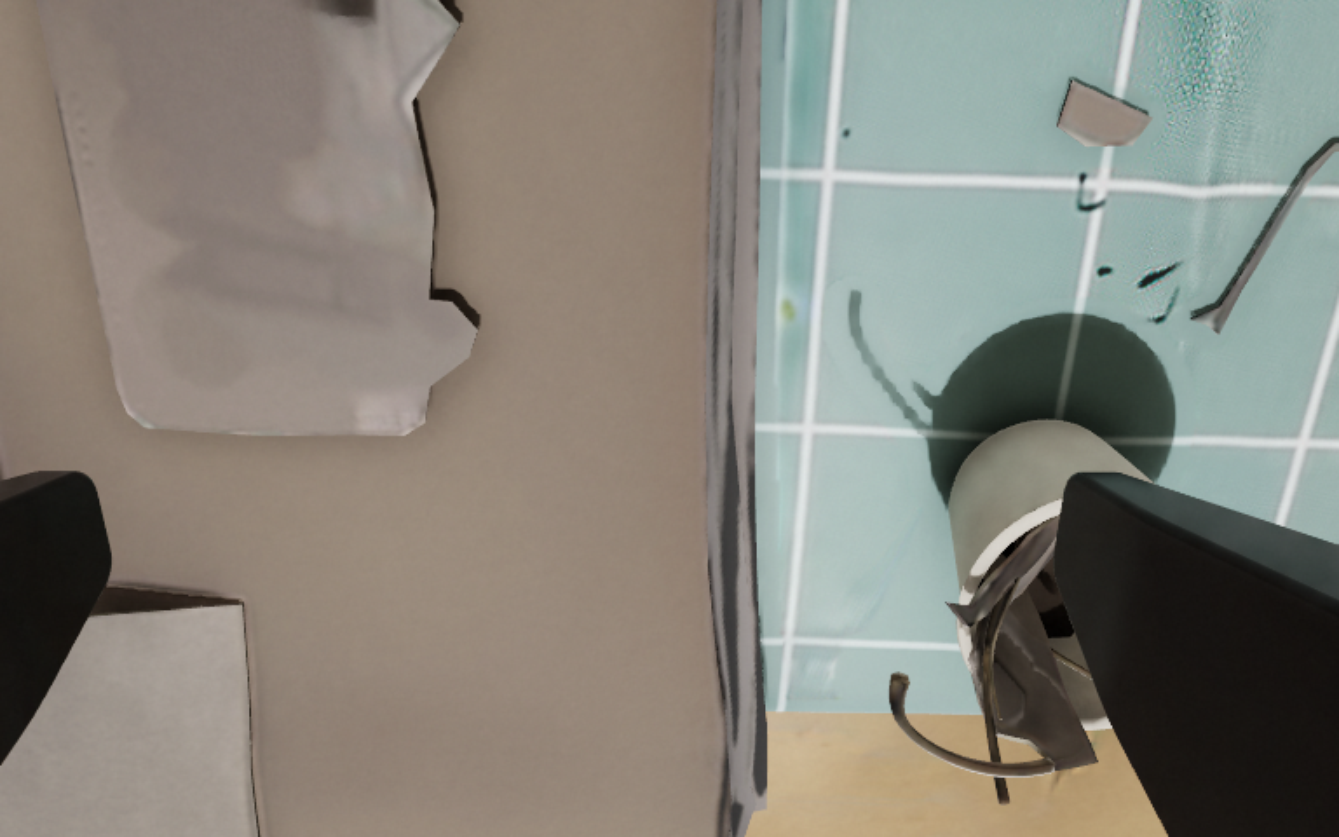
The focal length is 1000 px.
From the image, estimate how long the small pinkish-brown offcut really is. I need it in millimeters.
17
